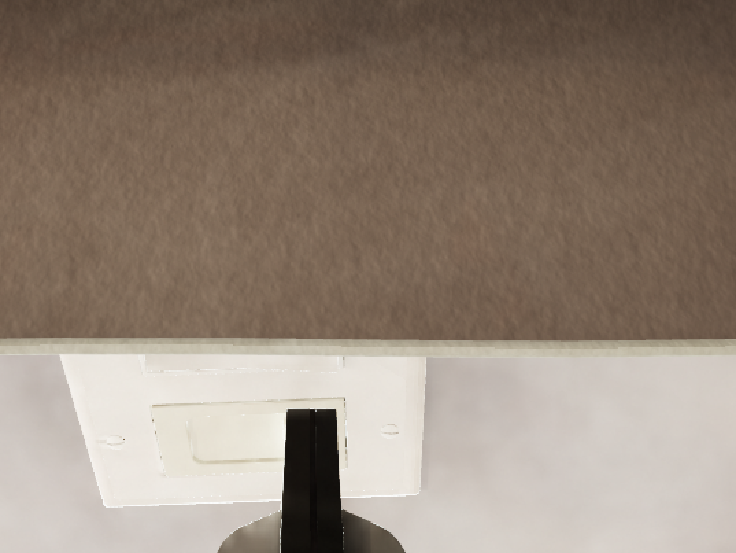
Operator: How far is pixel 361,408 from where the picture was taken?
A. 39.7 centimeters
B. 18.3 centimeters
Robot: B
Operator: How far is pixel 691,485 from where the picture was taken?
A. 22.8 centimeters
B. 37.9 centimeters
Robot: A
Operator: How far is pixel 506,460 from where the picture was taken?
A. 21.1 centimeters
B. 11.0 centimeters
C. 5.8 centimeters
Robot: A
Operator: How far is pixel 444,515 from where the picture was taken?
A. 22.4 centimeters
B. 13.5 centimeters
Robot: A
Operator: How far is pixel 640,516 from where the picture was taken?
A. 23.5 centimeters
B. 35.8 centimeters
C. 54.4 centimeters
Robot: A
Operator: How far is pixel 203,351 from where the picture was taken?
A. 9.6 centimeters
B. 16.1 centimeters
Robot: A
